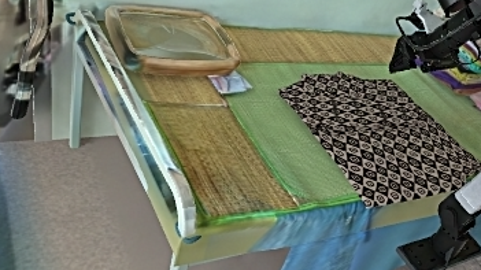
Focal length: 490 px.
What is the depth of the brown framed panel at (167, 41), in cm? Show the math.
Actual size ≈ 34.7 cm
Endpoints: (109, 36), (235, 48)
Apparent size = √((235 - 109)² + (48 - 36)²) = 127 px
Depth = focal length × actual size / apparent size = 490 × 34.7 / 127 = 133.9 cm
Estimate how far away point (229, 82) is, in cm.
140.9
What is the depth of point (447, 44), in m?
0.955
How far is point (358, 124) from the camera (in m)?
1.434
